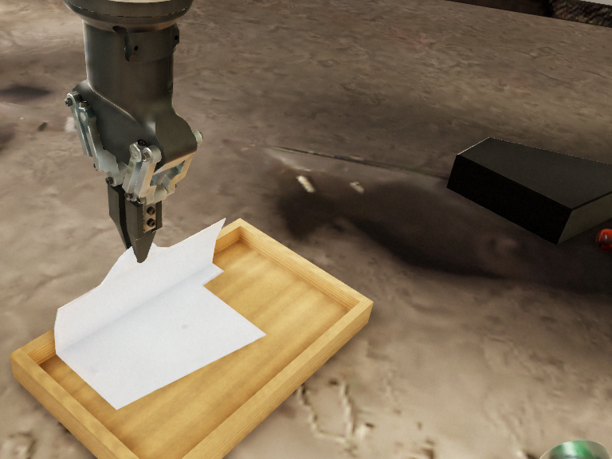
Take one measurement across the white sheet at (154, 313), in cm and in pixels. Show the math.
True size ≈ 9.9 cm
Opposite edges: (124, 252), (185, 375)
Apparent size = √((185 − 124)² + (375 − 252)²) = 137 px
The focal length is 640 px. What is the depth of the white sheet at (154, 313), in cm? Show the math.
Depth = focal length × true size / apparent size = 640 × 9.9 / 137 = 46.2 cm
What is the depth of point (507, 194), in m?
0.686
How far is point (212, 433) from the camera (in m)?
0.412
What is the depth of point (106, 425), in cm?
42.6
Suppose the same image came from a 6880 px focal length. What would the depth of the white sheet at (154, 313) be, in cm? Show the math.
Depth = focal length × true size / apparent size = 6880 × 9.9 / 137 = 497.2 cm
